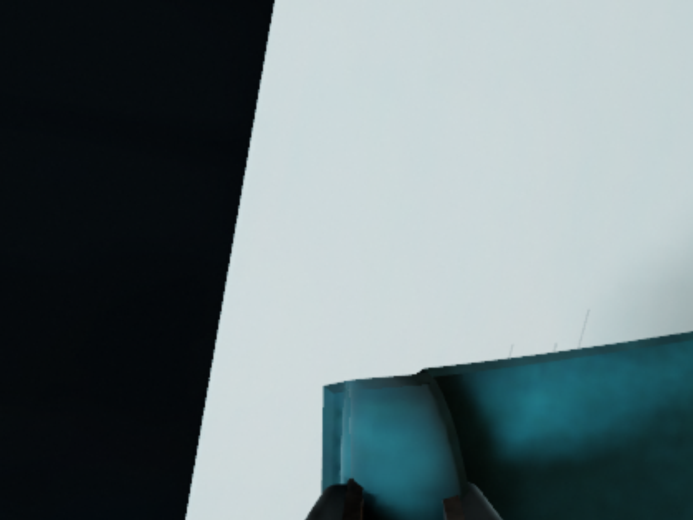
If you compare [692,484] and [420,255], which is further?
[420,255]

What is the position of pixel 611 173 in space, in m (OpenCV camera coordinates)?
(0.187, -0.061, 0.485)

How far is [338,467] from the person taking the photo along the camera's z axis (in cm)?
9.2

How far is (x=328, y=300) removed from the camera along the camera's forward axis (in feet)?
1.480

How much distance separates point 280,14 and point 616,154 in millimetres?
249

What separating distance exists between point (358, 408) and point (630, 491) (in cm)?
4.3

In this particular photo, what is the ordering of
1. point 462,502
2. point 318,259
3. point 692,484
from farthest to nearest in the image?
point 318,259 > point 692,484 > point 462,502

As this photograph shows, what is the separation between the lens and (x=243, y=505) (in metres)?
0.465

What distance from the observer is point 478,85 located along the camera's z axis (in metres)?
0.447

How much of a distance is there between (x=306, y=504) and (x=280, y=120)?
0.249m

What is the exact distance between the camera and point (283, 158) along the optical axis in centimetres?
42.5

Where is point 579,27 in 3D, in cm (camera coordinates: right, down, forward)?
(15.5, -15.5, 45.6)

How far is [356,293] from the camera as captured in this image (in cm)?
45.5

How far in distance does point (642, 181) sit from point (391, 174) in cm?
19.1

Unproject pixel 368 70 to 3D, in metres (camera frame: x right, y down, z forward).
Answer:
(0.013, -0.115, 0.427)

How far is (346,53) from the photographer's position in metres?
0.422

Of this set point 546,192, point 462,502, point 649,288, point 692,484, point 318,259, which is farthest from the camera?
point 649,288

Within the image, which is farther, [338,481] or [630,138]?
[630,138]

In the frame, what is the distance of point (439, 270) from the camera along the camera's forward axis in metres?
0.467

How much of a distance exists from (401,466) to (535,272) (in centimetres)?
42.8

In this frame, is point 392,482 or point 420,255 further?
point 420,255

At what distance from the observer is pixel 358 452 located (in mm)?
82

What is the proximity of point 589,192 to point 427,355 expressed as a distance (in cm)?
16.0
